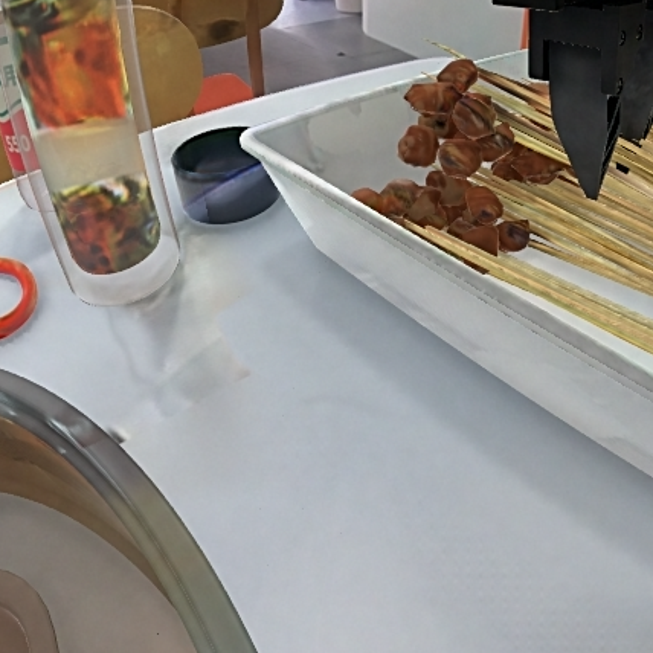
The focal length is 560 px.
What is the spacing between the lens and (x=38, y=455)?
24.4cm

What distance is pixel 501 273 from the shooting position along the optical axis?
0.225 metres

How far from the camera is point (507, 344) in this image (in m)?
0.182

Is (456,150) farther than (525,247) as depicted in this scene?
No

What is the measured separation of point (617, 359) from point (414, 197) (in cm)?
15.5

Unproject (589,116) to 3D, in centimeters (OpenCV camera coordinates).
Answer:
(9.4, -7.6, 17.4)

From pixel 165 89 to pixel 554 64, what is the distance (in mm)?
574

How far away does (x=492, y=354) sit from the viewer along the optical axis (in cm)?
20.1

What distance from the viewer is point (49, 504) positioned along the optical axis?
27.8 centimetres

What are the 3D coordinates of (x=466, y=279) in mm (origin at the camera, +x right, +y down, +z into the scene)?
(42, -14, 164)

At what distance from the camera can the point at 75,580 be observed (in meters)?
0.247

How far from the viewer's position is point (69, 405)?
0.741ft

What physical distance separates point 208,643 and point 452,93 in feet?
0.795

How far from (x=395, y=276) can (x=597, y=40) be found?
0.389 ft

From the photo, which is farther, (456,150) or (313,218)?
(313,218)

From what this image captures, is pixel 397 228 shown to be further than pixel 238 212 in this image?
No

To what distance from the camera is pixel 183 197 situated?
12.29 inches
